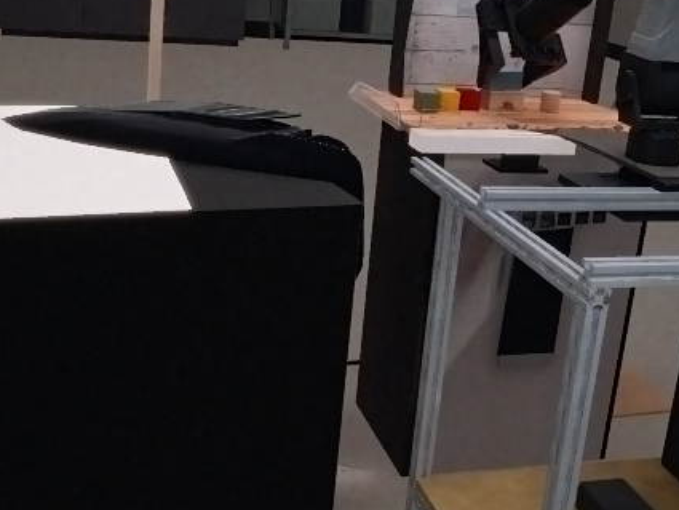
What's the camera depth reading for the surface at (297,207), in cm? No need to be exact. Just the number.
=> 111
How far from the black box at (131,338) is the wooden arch block at (518,99), in cm? No need to be exact. Just the number.
=> 71
What is the depth separation between the surface at (23,139) and the wooden arch block at (518,99), the farther of the two, in cm? No need to be exact. Just the number.
=> 22
Measure the surface at (67,477) to the surface at (181,224), straight line. Report lengths in cm. No need to be exact. Just the number.
=> 30
In this picture, how far from the camera is the surface at (320,368), in cm? No need to be exact. Just the number.
=> 119
